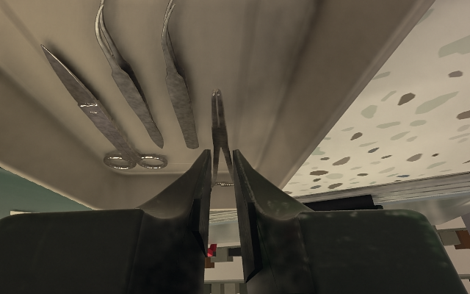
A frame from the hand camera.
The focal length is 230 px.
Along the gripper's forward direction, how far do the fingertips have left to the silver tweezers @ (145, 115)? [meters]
Roughly 0.018m.
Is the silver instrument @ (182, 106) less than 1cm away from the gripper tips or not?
no
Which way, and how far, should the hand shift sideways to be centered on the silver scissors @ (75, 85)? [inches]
2.9in to the left to line up with the silver scissors @ (75, 85).
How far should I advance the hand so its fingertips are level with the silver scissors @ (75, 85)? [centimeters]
The silver scissors @ (75, 85): 1.5cm.
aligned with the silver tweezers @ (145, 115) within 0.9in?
no
